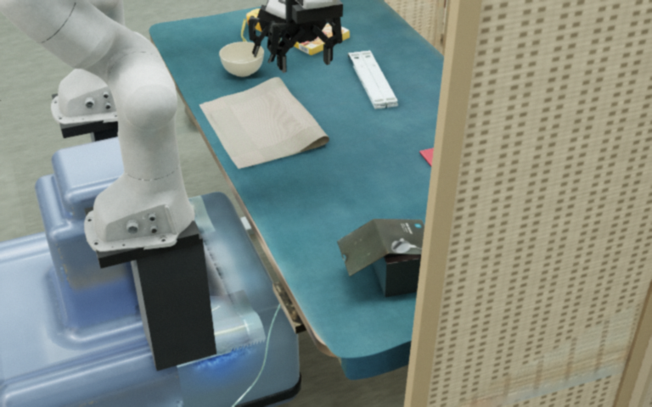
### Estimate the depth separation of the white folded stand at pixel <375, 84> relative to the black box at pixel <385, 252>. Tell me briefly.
Something like 0.6 m.

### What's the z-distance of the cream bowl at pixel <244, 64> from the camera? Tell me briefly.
Maybe 2.3 m.

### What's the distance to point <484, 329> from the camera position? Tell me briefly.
Somewhere near 1.5 m.

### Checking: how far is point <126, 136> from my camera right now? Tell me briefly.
1.7 m, roughly.

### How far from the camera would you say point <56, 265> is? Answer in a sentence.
It's roughly 2.0 m from the lens.

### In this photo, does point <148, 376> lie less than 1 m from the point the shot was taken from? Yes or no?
no

